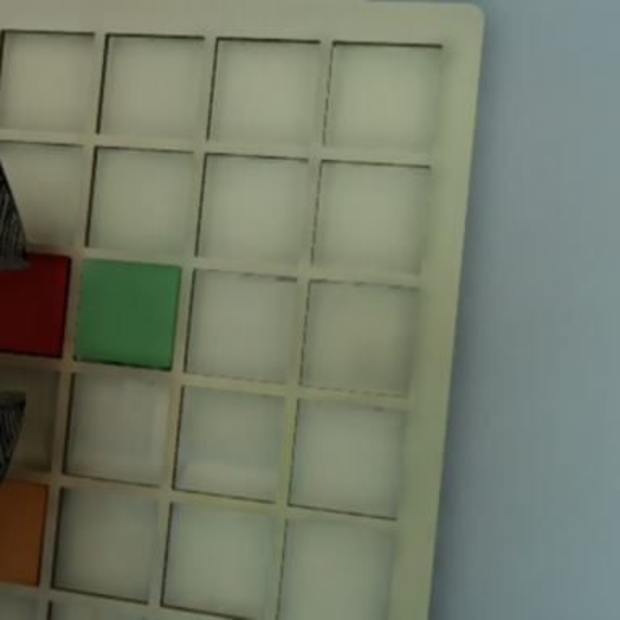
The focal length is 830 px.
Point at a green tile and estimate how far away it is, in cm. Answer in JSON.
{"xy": [142, 312], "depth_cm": 20.8}
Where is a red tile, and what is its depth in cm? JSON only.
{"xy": [41, 317], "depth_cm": 21.3}
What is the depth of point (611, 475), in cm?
19.3
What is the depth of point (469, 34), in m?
0.20
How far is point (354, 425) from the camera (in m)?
0.20
